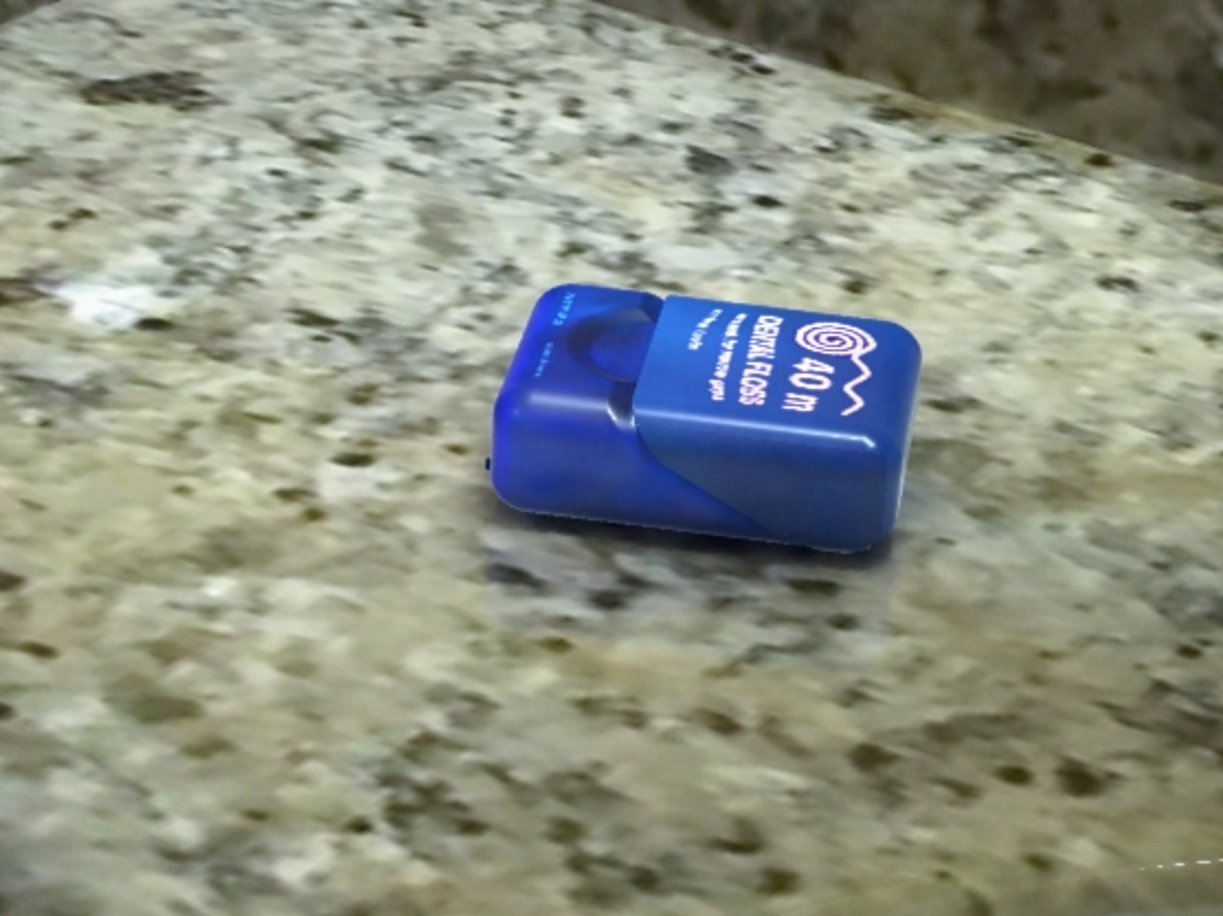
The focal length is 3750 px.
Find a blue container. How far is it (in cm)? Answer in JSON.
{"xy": [587, 418], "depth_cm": 46.9}
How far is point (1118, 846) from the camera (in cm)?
41.7
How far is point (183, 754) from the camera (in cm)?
42.6
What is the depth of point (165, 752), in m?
0.426
